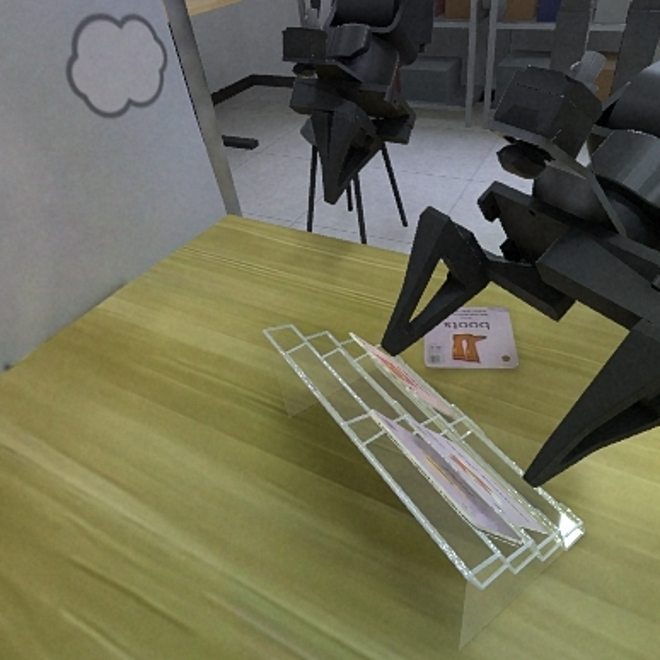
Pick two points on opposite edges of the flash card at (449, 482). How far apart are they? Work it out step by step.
Actual size ≈ 8.2 cm
Edge pixels: (383, 414), (502, 537)
Size in the image = √((502 − 383)² + (537 − 414)²) = 171 px
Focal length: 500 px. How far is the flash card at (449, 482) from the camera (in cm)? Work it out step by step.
Distance = focal length × actual size ÷ size in the image = 500 × 8.2 ÷ 171 = 24.0 cm
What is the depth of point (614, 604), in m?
0.28
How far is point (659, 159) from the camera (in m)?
0.21
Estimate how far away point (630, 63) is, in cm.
71.6
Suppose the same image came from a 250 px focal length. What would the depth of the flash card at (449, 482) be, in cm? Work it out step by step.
Distance = focal length × actual size ÷ size in the image = 250 × 8.2 ÷ 171 = 12.0 cm
